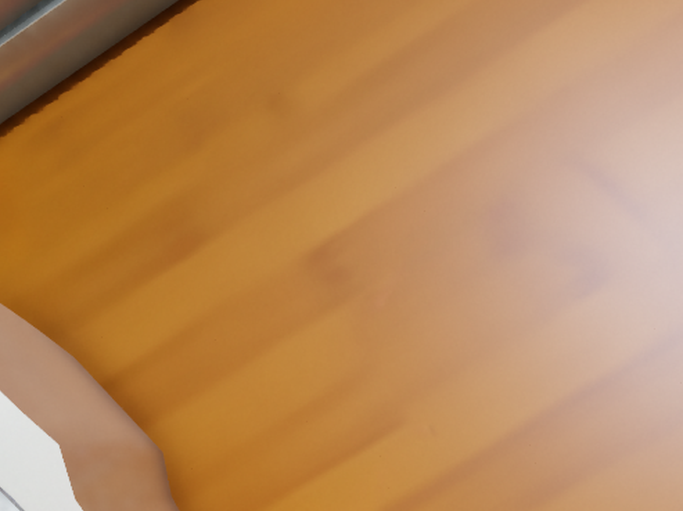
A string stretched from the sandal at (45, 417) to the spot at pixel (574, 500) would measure 5.6 inches.
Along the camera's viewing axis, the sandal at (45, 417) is 11.8 inches out.
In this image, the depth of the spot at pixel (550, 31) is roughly 13.7 inches.
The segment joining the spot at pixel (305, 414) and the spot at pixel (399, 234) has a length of 2.4 inches.
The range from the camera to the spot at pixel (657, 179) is 12.9 inches.
